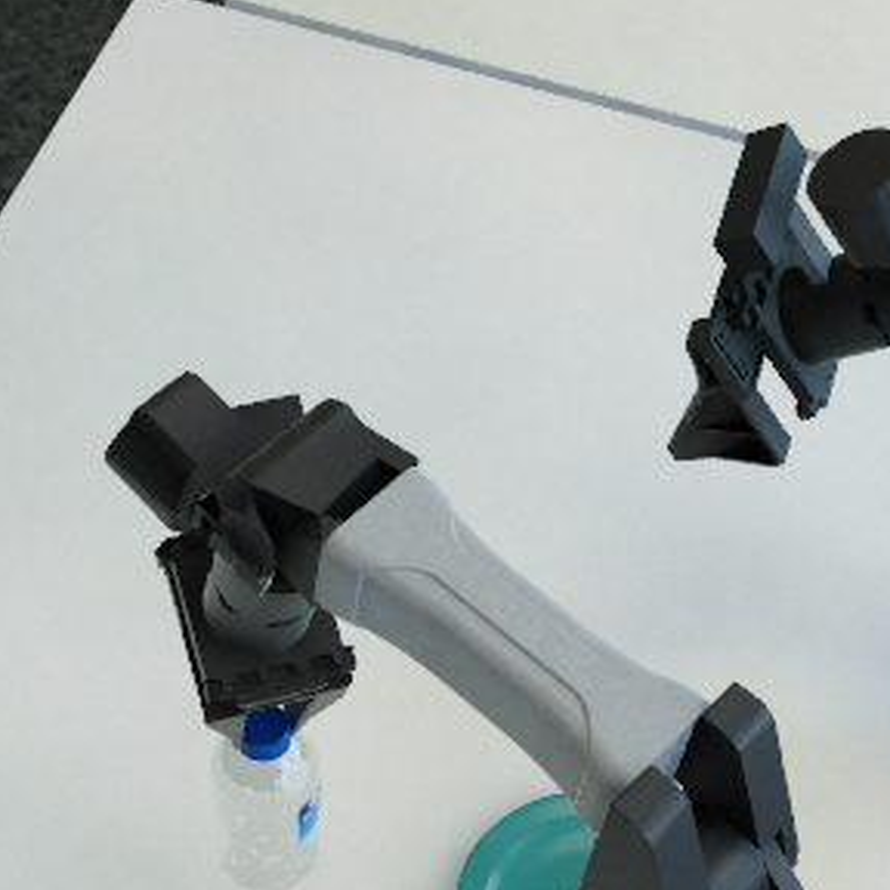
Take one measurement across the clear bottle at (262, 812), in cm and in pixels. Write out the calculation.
Physical size ≈ 5.9 cm
Endpoints: (216, 817), (321, 808)
Size in the image = √((321 - 216)² + (817 - 808)²) = 105 px
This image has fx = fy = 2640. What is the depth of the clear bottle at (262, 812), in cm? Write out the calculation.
Distance from the camera = focal length · physical size / size in the image = 2640 · 5.9 / 105 = 148.3 cm
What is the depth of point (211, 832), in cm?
159.5
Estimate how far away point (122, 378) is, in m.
1.81
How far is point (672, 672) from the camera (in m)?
1.69
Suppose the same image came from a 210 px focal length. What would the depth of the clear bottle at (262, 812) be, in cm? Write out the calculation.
Distance from the camera = focal length · physical size / size in the image = 210 · 5.9 / 105 = 11.8 cm
